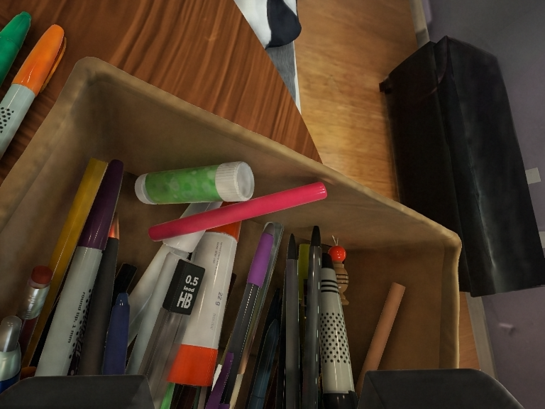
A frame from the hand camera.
the purple gripped pen seen at x=220, y=390 to the grey pen seen at x=290, y=336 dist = 5.2cm
which nearer the purple gripped pen seen at x=220, y=390 or pixel x=478, y=207 = The purple gripped pen seen at x=220, y=390
farther object (the grey pen seen at x=290, y=336 | the pink marker seen at x=245, y=211) = The grey pen
measured depth of pixel x=347, y=217 = 18.4cm
estimated depth of pixel x=403, y=275 = 19.2cm
lens-to-pixel x=279, y=18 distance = 87.6cm
